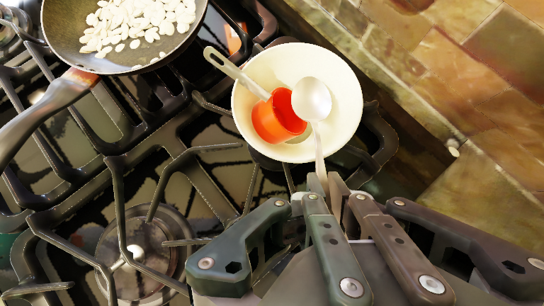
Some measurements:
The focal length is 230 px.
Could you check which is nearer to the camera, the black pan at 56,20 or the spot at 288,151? spot at 288,151
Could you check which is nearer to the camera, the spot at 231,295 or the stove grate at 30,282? spot at 231,295
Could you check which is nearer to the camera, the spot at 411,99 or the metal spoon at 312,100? metal spoon at 312,100
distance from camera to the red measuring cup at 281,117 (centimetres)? 25.9
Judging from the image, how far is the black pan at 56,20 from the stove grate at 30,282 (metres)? 0.308
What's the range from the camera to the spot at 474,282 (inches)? 3.4
